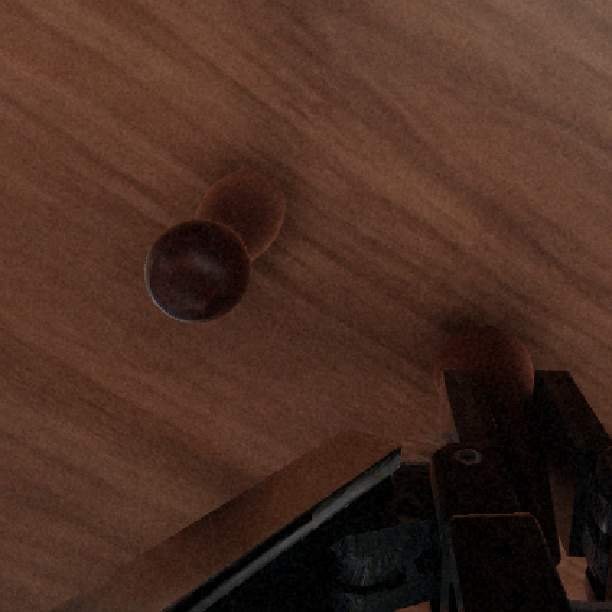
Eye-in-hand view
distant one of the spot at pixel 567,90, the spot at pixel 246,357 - The spot at pixel 246,357.
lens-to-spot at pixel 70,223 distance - 200 millimeters.
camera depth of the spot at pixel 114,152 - 193 millimeters.
